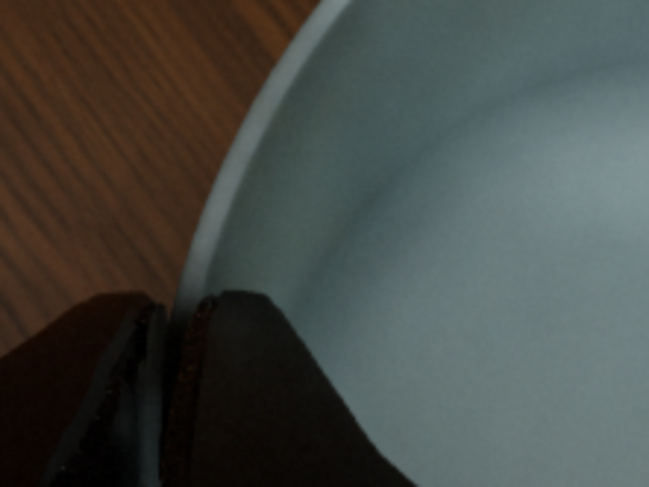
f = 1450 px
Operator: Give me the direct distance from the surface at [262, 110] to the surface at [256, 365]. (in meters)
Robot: Somewhere around 0.026 meters.
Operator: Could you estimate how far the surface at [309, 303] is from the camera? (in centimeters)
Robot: Around 13.4 centimeters.
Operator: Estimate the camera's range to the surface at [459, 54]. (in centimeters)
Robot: The depth is 12.5 centimeters.
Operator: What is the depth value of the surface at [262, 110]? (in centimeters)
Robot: It's roughly 9.4 centimeters from the lens.
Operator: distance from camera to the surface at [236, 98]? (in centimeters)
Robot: Somewhere near 28.7 centimeters.
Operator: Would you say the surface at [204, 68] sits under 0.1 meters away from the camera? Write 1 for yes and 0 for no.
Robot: 0
